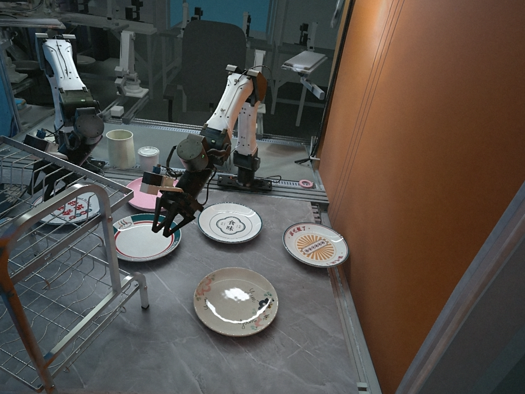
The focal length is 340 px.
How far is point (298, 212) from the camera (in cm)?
117.6
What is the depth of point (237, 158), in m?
1.148
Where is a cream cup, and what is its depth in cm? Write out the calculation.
Pixel: (127, 158)
Edge pixels: (119, 129), (122, 169)
Size in the image = √((122 − 119)² + (169 − 129)²) = 40 px
Actual size ≈ 15.0 cm
Depth = focal length × actual size ÷ size in the image = 340 × 15.0 ÷ 40 = 127.5 cm
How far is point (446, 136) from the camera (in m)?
0.561
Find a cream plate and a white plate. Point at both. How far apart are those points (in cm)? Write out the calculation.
Cream plate: at (217, 306), depth ≈ 78.5 cm
White plate: at (232, 219), depth ≈ 107.3 cm
Offset across the image ≈ 18.1 cm
Depth offset = 107.3 − 78.5 = 28.8 cm
Total distance = √(offset across the image² + depth offset²) = √(18.1² + 28.8²) = 34.0 cm
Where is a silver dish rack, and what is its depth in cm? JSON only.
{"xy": [26, 331], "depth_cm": 44.2}
